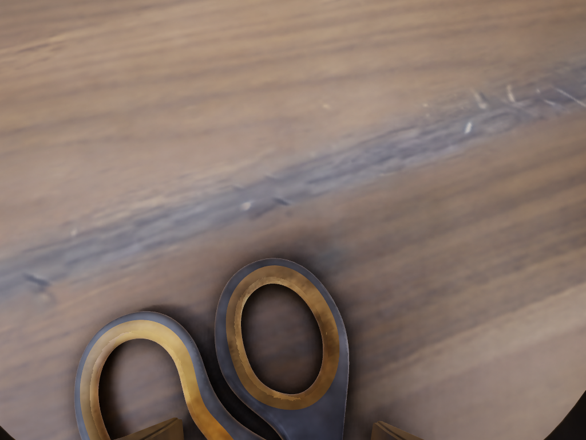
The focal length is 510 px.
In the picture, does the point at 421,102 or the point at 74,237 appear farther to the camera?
the point at 421,102

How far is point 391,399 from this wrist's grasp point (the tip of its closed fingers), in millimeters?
38

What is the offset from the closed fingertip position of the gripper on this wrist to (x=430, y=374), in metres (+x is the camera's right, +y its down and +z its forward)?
(0.050, -0.013, 0.014)

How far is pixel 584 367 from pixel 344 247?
0.090 meters

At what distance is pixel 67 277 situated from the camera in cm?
17.4

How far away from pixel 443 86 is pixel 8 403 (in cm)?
19.6

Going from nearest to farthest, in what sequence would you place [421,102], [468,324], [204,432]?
[204,432], [468,324], [421,102]

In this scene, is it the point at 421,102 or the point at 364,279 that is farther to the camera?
the point at 421,102

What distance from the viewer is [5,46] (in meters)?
0.207

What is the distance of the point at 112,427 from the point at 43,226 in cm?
7.3

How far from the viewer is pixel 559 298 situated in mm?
181

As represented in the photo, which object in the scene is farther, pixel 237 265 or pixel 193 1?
pixel 193 1

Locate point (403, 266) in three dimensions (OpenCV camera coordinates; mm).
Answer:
(40, 17, 182)

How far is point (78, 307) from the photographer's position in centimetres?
17.0

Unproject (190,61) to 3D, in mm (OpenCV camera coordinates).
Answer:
(-42, -65, 209)

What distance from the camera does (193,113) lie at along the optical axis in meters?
0.200

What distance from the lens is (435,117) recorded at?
0.675 ft

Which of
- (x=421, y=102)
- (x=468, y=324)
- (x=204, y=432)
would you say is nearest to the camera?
(x=204, y=432)

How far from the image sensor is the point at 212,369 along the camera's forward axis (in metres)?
0.165

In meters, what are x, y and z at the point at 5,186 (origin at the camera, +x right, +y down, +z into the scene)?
(-0.104, -0.012, 0.185)

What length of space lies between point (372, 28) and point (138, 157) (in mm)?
113

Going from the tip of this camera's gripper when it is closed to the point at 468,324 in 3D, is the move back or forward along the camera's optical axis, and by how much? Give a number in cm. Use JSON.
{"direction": "forward", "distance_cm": 2.1}

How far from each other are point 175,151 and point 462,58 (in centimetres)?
12.7

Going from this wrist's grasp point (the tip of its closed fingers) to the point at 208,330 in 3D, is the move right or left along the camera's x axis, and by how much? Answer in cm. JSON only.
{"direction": "left", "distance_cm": 2.4}

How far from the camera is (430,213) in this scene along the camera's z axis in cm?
19.0

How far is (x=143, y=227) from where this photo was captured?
18.2 cm

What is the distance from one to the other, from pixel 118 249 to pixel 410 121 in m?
0.122
